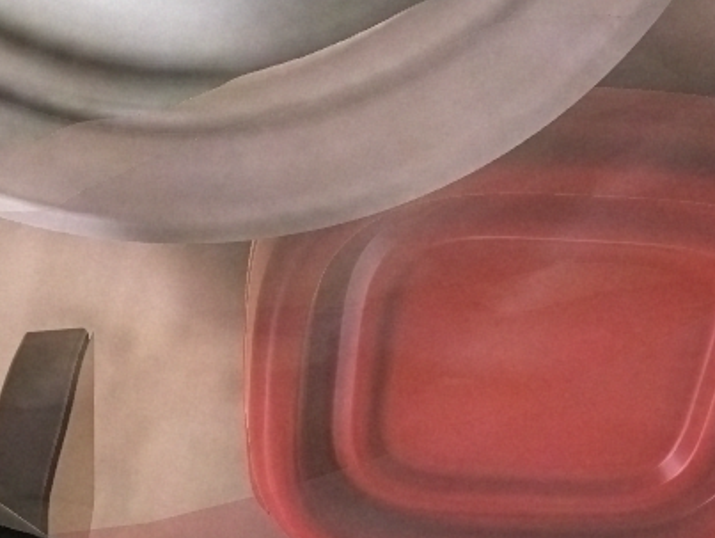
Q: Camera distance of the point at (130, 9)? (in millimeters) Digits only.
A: 141
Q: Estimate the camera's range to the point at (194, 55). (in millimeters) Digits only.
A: 145
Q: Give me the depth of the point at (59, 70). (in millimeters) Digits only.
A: 144
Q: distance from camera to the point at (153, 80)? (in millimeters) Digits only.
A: 146
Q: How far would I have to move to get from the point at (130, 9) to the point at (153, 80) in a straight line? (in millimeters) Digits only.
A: 8
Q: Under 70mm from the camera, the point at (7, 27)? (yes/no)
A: No
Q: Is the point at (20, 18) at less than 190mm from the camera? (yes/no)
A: Yes
